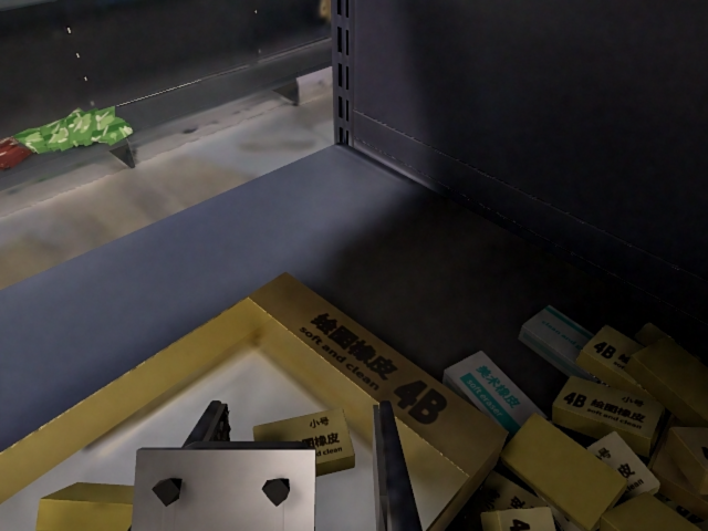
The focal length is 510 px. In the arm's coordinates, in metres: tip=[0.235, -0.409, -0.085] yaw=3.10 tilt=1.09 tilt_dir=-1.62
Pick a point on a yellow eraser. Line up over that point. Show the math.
Yellow eraser: pixel (638, 415)
Spot straight below the gripper: (303, 448)
Offset right in the picture ≈ 0.130 m
Offset up in the picture ≈ 0.009 m
Picture right, in the arm's axes = (cos(yaw), sin(yaw)) = (cos(3.10), sin(3.10)) = (-0.999, 0.042)
Picture up, in the arm's axes = (-sin(yaw), cos(yaw)) = (-0.042, -0.999)
Move = offset right × picture right + offset up × picture up = 0.130 × (-0.999, 0.042) + 0.009 × (-0.042, -0.999) = (-0.130, -0.004) m
Target = tip + move = (0.235, -0.409) + (-0.130, -0.004) = (0.105, -0.413) m
Length of the move = √((-0.130)² + (-0.004)²) = 0.130 m
Lined up before the move (within 0.02 m)? 0.130 ≥ 0.02, so no
